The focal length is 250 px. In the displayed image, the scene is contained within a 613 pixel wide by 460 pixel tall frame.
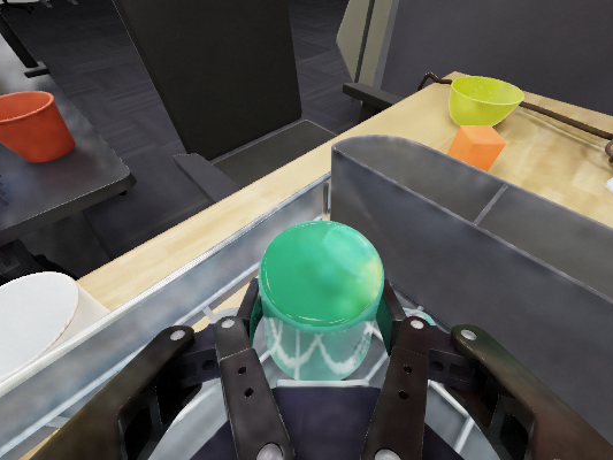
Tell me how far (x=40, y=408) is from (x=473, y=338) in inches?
8.42

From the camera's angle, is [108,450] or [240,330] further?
[240,330]

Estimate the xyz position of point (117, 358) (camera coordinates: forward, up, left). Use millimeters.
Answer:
(155, -77, 114)

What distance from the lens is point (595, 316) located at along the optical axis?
0.103 metres

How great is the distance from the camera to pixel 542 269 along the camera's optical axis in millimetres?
108

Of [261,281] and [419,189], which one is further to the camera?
[419,189]

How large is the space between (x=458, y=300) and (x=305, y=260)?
111mm

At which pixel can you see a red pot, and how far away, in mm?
(29, 110), 396 mm

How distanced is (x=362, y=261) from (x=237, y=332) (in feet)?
0.201

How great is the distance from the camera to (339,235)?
126 mm

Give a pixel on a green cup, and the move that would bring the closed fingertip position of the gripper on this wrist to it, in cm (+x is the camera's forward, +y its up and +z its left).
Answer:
[343, 271], offset (-4.1, 1.6, -0.9)

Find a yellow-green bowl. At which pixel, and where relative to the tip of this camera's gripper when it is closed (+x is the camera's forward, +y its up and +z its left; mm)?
[485, 96], offset (337, 302, -350)

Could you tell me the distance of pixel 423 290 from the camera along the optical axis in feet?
0.591

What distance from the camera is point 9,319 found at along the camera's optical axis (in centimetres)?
19.2

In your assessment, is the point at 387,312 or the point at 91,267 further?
the point at 91,267

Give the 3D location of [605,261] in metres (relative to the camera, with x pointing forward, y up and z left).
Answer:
(0.126, -0.016, -0.155)

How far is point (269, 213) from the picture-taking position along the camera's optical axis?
0.172 m

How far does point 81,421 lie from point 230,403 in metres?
0.040

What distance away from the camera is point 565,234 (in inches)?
5.24

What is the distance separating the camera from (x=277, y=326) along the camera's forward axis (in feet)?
0.369
